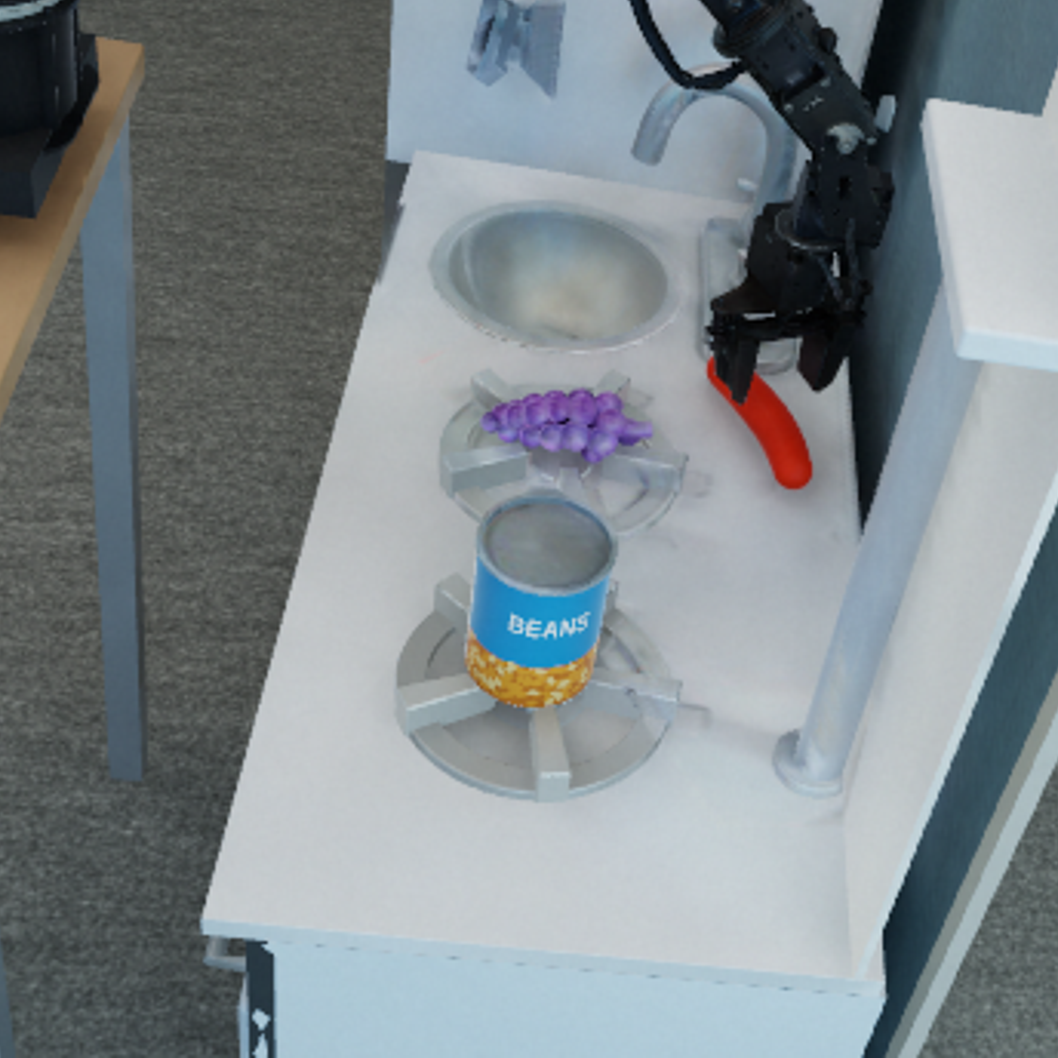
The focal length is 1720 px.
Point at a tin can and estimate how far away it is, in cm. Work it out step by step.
Position in the image: (512, 650)
Opposite edges: (530, 706), (552, 489)
Size in the image = √((552 - 530)² + (706 - 489)²) = 218 px
Physical size ≈ 10.1 cm
Distance = focal length · physical size / size in the image = 1720 · 10.1 / 218 = 79.7 cm
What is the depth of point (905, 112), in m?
1.165
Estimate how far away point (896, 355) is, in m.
1.081
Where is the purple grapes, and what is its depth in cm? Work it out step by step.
Position in the image: (542, 425)
Opposite edges: (502, 402), (648, 439)
Size in the image = √((648 - 502)² + (439 - 402)²) = 151 px
Physical size ≈ 8.1 cm
Distance = focal length · physical size / size in the image = 1720 · 8.1 / 151 = 92.3 cm
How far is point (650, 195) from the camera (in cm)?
116.8
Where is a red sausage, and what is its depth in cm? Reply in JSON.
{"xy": [761, 419], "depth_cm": 98.0}
